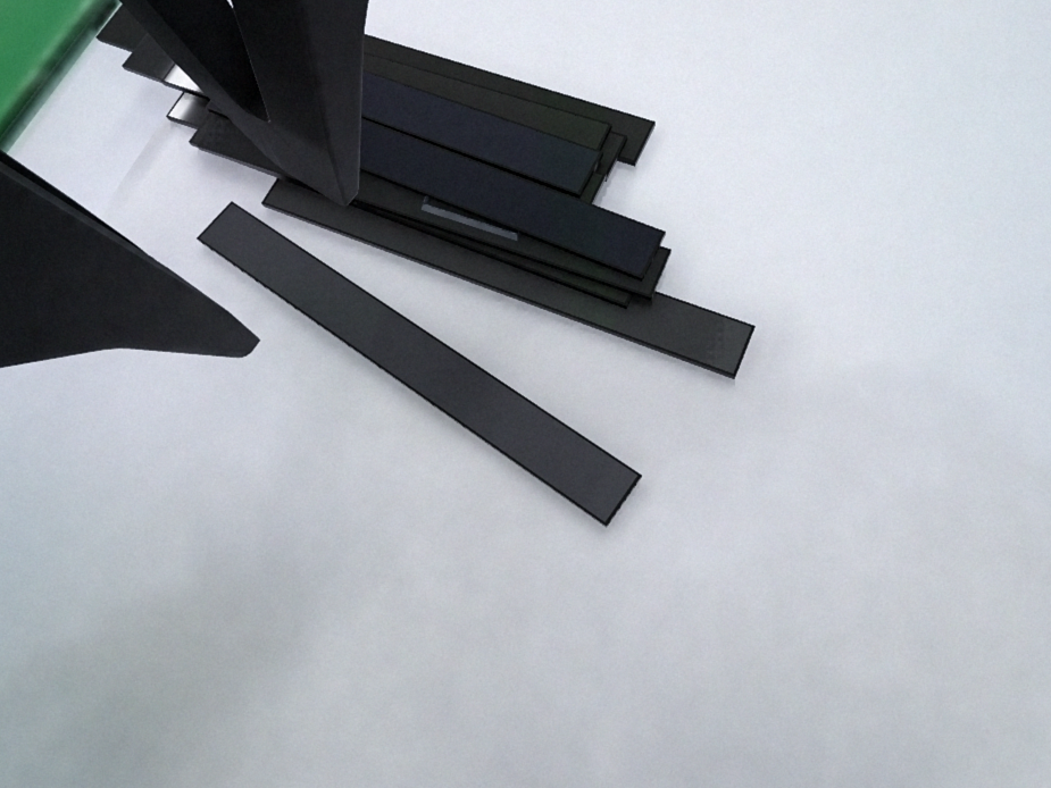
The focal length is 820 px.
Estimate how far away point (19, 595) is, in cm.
12.2
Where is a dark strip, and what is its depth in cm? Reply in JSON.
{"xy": [477, 400], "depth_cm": 12.4}
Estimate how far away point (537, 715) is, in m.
0.108
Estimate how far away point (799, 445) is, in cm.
11.8
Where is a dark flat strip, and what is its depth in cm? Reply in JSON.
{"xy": [665, 319], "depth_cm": 12.5}
